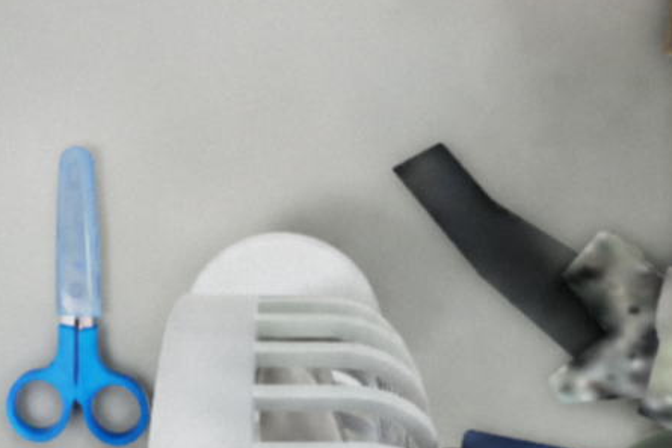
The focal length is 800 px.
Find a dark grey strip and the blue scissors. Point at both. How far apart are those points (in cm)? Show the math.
Dark grey strip: pixel (539, 282), depth: about 31.6 cm
Blue scissors: pixel (61, 374), depth: about 33.5 cm
Gap in the image plane: about 19.8 cm
Depth gap = 33.5 - 31.6 = 1.9 cm
Distance = sqrt(gap in the image plane^2 + depth gap^2) = sqrt(19.8^2 + 1.9^2) = 19.9 cm
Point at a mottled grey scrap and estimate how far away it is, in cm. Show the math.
Location: (625, 316)
Edge pixels: (597, 400), (621, 238)
Span in the image = sqrt((621 - 597)^2 + (400 - 238)^2) = 164 px
Physical span: about 6.6 cm
Depth = focal length * physical span / span in the image = 800 * 6.6 / 164 = 32.2 cm
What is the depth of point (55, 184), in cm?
31.9
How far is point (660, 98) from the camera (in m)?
0.296
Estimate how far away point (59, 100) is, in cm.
30.9
